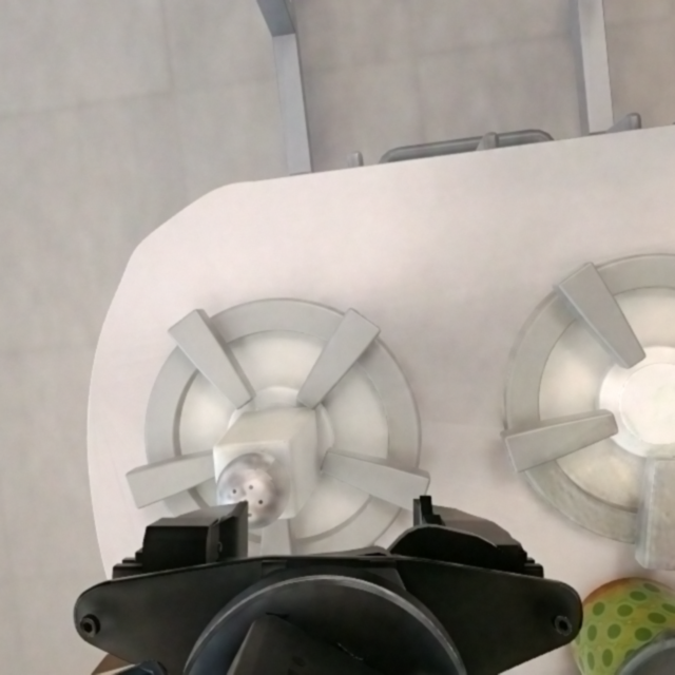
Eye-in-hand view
Tell me the distance from the viewpoint to point column 359, row 465. Measure in centimeters.
Answer: I'd estimate 27cm.
When you look at this picture and think about how far things are from the camera, which would you say is nearer, point column 533, row 522 or the container @ column 274, row 441?
Answer: Going with the container @ column 274, row 441.
Does point column 581, row 507 appear deeper in the image than point column 169, row 554?
Answer: yep
Need depth of point column 437, row 582 from the camera. Measure in centimeters.
Answer: Depth: 12cm.
distance from camera to point column 147, row 528, in centimeters?
Answer: Around 14cm.
